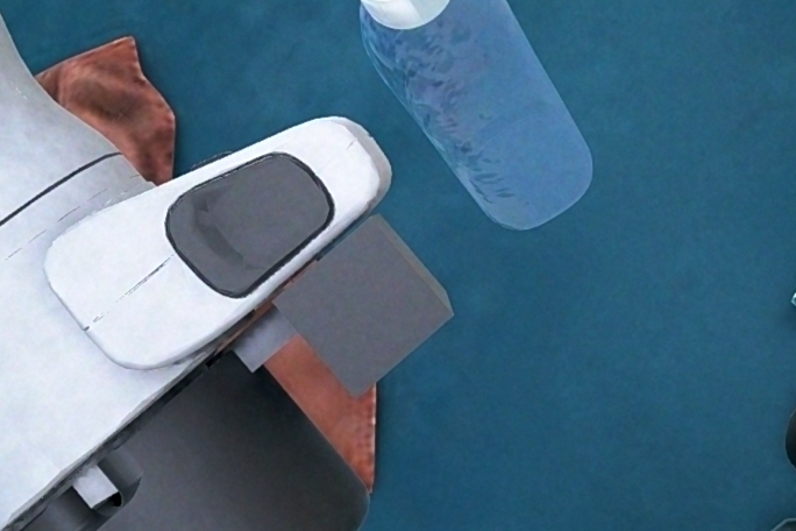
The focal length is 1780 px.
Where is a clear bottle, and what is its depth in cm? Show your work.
Location: (527, 161)
Endpoints: (423, 131), (537, 57)
Size in pixels = sqrt((537 - 423)**2 + (131 - 57)**2) = 136 px
Actual size ~ 4.7 cm
Distance from the camera = focal length * actual size / size in pixels = 1780 * 4.7 / 136 = 61.5 cm
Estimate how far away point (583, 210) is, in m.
0.701
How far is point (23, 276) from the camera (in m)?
0.350
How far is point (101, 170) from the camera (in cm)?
37.4
